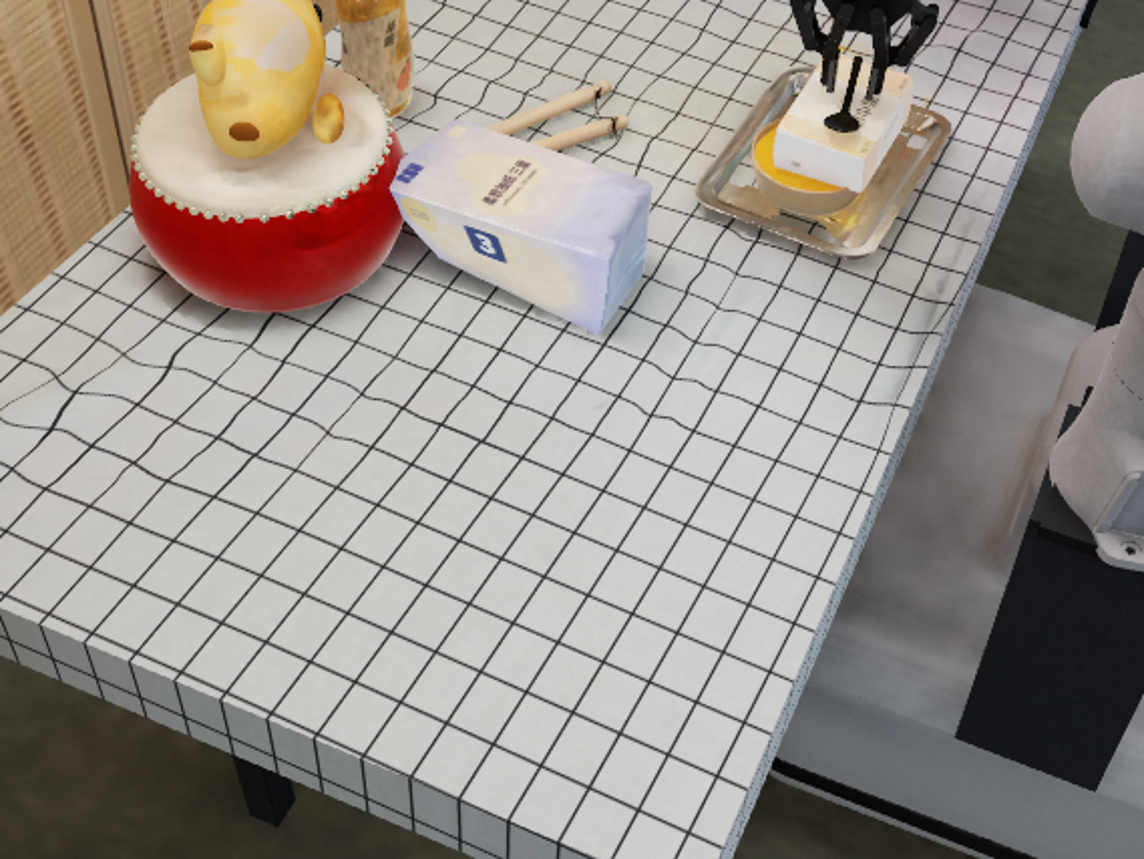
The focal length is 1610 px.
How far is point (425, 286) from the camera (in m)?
1.46
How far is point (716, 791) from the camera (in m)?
1.13
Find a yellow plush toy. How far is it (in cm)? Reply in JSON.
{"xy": [246, 69], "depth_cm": 132.0}
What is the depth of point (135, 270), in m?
1.46
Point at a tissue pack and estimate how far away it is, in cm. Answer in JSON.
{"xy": [555, 262], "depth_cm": 139.3}
